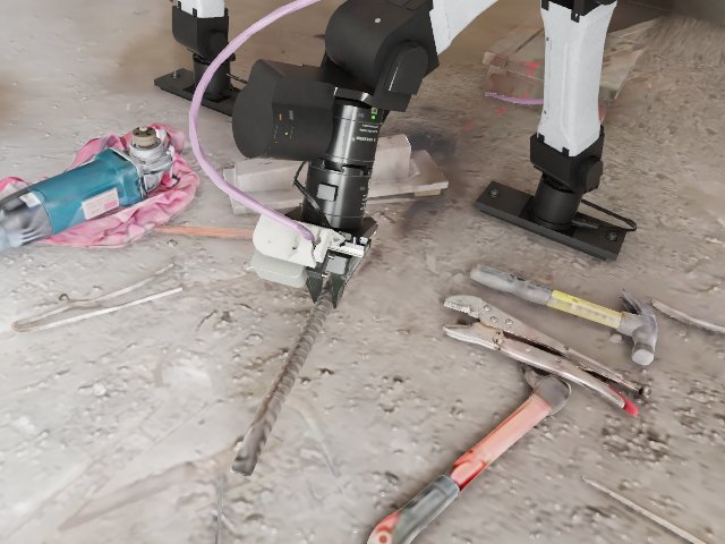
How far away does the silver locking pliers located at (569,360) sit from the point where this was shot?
26 in
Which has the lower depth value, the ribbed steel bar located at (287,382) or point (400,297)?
the ribbed steel bar located at (287,382)
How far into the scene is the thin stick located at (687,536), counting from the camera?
20 in
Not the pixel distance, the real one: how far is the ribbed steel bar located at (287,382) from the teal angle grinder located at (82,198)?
15 in
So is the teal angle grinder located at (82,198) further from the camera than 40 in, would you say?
no
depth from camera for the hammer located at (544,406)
24 in
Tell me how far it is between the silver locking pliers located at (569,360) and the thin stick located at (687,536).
8 in
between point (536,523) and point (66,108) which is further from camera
point (66,108)
